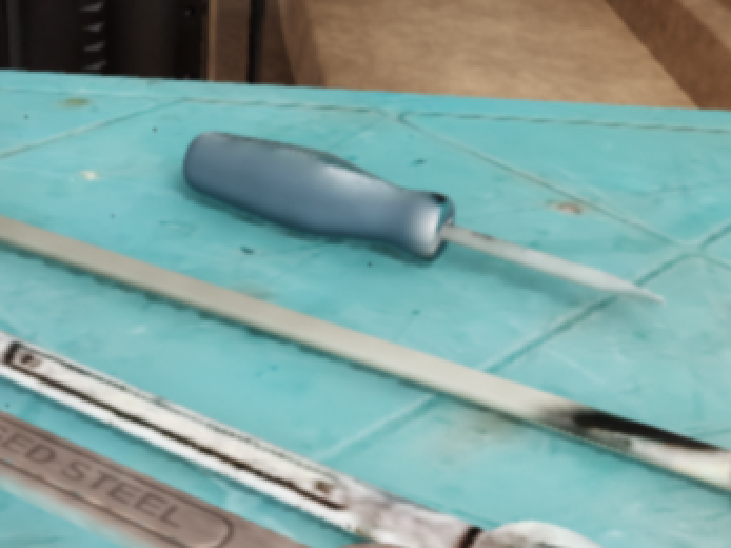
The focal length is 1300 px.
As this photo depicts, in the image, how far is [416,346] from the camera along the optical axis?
354 millimetres

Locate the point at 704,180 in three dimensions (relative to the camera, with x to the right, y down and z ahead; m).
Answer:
(0.117, -0.033, 0.459)

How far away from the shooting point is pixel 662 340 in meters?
0.37

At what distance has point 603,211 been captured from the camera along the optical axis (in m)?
0.43

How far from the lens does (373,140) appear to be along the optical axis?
18.43 inches

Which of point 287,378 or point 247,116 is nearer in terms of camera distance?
point 287,378

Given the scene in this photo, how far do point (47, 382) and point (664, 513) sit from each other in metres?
0.15

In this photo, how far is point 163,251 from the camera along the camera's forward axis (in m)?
0.39

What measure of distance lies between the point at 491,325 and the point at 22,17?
0.51 metres

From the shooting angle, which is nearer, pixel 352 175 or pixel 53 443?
pixel 53 443

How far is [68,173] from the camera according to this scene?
0.43 metres

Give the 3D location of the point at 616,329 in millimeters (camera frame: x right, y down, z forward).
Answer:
(70, 15, 370)

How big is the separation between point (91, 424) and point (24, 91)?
210 mm

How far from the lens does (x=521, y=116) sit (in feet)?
1.63

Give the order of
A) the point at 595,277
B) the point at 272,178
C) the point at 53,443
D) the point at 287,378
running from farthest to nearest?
the point at 272,178 > the point at 595,277 > the point at 287,378 > the point at 53,443

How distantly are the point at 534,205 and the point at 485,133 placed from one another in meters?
0.06

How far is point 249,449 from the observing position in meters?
0.30
